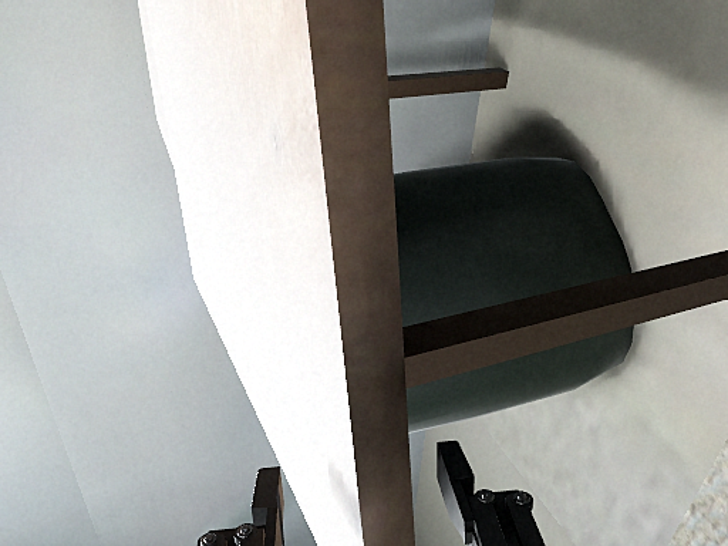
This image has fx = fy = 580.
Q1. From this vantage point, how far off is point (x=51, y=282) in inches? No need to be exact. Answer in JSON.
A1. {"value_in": 45}

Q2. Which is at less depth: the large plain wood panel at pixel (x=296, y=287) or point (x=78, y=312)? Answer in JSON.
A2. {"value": "large plain wood panel at pixel (x=296, y=287)"}

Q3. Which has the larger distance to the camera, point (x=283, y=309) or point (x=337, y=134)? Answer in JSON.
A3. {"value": "point (x=283, y=309)"}

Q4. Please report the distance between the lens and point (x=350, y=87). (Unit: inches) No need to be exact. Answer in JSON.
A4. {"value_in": 5}

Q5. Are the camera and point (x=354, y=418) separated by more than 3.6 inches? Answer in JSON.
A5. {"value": true}

